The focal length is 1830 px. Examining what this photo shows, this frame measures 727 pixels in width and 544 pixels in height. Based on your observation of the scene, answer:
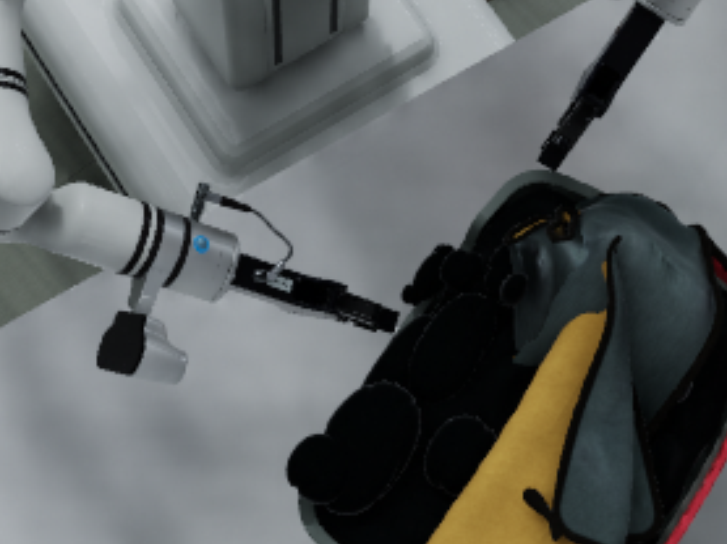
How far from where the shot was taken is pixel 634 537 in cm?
140.2

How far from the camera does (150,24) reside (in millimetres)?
2172

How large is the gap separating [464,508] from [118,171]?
951mm

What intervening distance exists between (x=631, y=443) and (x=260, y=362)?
1.302ft

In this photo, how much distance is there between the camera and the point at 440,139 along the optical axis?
1.723 meters

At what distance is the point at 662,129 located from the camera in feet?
5.685

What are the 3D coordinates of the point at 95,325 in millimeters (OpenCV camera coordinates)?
(-243, 49, 1658)

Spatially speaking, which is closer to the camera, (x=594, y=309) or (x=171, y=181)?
(x=594, y=309)

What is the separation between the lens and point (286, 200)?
170.0 cm

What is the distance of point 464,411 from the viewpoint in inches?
56.64

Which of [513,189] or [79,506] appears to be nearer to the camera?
[513,189]

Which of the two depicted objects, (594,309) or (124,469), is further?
(124,469)

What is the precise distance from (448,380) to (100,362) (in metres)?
0.271

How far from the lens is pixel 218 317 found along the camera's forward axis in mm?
1663

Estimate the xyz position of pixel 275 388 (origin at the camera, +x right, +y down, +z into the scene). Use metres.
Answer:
(-0.079, 0.105, 1.645)

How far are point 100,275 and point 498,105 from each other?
407mm

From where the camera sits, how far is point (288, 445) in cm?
162.9
